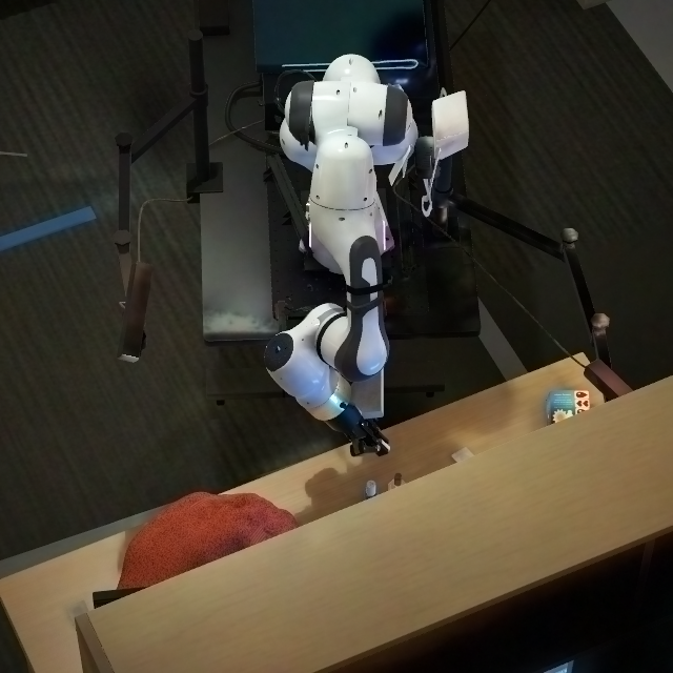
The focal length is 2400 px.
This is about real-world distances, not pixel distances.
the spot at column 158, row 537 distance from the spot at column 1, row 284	1.6 metres.
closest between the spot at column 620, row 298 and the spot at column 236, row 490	The spot at column 236, row 490.
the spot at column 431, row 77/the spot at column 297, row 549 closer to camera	The spot at column 297, row 549.
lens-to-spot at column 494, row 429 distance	4.6 metres.
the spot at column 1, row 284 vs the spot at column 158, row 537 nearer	The spot at column 158, row 537.
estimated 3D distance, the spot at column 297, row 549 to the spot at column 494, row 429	1.1 metres.
